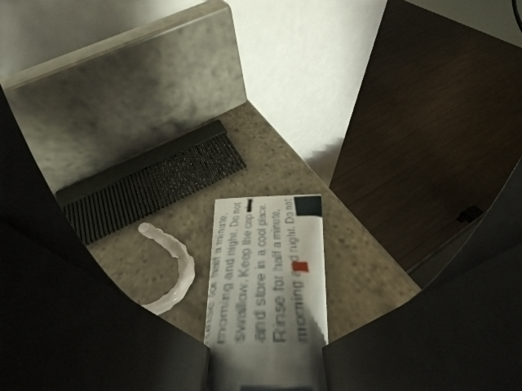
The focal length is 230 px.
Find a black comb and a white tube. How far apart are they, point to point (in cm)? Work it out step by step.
Black comb: pixel (108, 206), depth ≈ 17.4 cm
White tube: pixel (250, 251), depth ≈ 10.1 cm
Gap in the image plane ≈ 11.4 cm
Depth gap = 17.4 - 10.1 = 7.3 cm
Distance = √(gap in the image plane² + depth gap²) = √(11.4² + 7.3²) = 13.5 cm
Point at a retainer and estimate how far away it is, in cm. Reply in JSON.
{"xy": [145, 227], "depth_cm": 15.4}
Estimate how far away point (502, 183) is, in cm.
104.9
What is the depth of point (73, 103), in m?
0.148
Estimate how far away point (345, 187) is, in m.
1.120
